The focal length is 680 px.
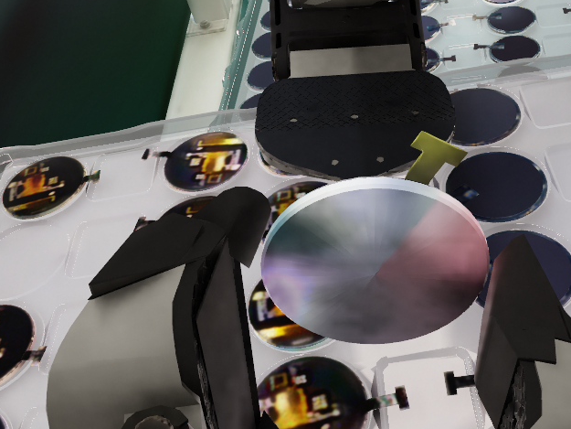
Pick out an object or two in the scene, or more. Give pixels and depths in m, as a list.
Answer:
- shiny round disc (428, 252): 0.130 m
- dark round disc (509, 187): 0.302 m

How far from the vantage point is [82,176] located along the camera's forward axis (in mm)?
377

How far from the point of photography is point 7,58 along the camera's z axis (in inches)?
32.81

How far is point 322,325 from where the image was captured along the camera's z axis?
14.7 centimetres

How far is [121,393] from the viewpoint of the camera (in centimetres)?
9.1

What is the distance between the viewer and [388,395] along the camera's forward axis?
0.25 m

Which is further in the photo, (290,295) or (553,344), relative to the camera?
(290,295)

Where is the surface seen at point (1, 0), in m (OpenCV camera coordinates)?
(-0.373, -0.282, 0.946)

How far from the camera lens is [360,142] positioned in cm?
19.6

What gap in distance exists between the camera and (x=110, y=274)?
0.09m

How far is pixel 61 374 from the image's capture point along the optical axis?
0.09 m

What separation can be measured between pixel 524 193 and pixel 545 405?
21.1 centimetres

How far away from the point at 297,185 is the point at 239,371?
0.721 feet

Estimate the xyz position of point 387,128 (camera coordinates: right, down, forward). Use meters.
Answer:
(0.030, -0.025, 0.197)

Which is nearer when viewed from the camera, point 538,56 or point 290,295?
point 290,295

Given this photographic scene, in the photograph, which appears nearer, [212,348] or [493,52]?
[212,348]

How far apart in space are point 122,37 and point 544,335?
2.528 ft

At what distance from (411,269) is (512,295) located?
23 mm
